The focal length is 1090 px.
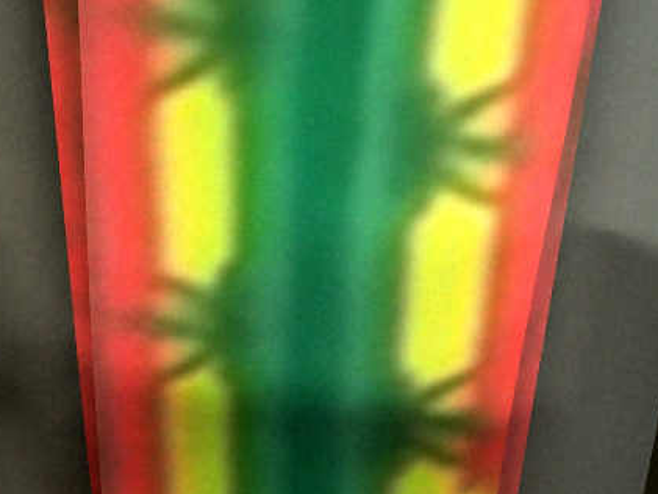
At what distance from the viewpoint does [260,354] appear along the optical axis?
0.378ft

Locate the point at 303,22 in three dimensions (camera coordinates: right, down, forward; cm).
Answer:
(-0.2, -2.0, 9.9)

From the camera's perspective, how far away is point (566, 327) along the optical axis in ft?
0.423

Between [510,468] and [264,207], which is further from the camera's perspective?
[510,468]

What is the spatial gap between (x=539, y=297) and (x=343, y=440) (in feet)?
0.087

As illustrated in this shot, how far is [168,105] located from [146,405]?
35mm

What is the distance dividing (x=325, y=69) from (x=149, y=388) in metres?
0.040

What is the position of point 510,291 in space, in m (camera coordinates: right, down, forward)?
(0.019, 0.005, 0.114)

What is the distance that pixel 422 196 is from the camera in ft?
0.354

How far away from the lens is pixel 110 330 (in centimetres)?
11.3

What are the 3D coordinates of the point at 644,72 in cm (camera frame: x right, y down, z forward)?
(3.3, -1.8, 11.5)

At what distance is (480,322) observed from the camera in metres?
0.115

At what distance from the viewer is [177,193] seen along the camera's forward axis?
0.348ft

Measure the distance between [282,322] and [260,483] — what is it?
0.070 ft

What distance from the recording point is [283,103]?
0.337 feet

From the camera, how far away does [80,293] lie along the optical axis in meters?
0.116

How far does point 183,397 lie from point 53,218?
24 mm

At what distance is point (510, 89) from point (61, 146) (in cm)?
4.4

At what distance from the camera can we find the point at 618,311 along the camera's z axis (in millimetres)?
128
